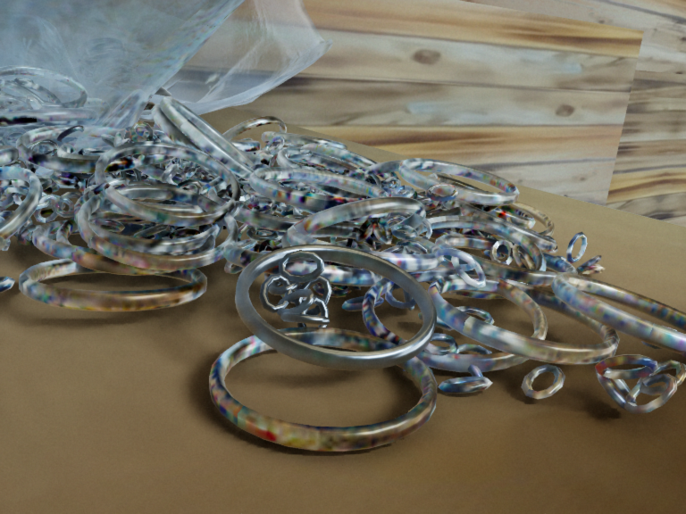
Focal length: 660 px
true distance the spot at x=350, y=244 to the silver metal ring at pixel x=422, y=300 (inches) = 1.4
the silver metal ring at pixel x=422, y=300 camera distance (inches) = 3.3
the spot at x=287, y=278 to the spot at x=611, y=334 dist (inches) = 1.6
